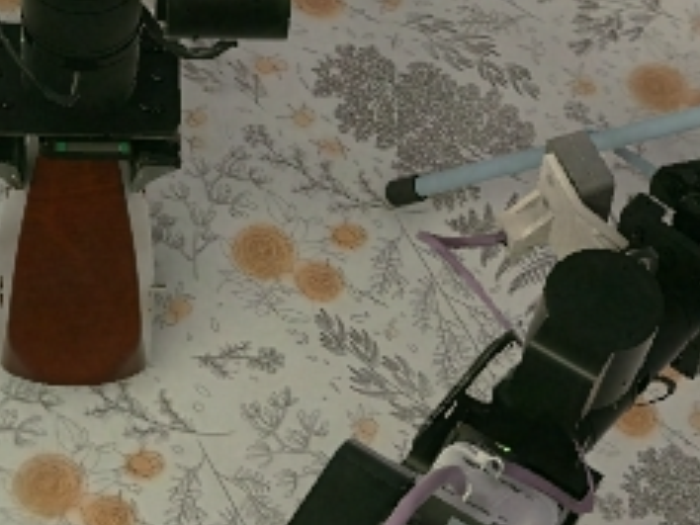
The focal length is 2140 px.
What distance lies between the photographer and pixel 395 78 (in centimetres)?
143.8

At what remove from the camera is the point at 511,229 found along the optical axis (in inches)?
44.98

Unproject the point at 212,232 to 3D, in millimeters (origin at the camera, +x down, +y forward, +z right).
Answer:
(-19, 1363, -86)

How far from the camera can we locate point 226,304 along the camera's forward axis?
133.9cm

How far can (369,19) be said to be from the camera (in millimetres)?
1460

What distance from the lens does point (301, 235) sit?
1.369 metres

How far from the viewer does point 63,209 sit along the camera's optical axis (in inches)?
46.76

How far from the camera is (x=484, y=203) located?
1397 mm

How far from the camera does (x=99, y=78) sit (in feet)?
3.521

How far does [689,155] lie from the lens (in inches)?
56.47
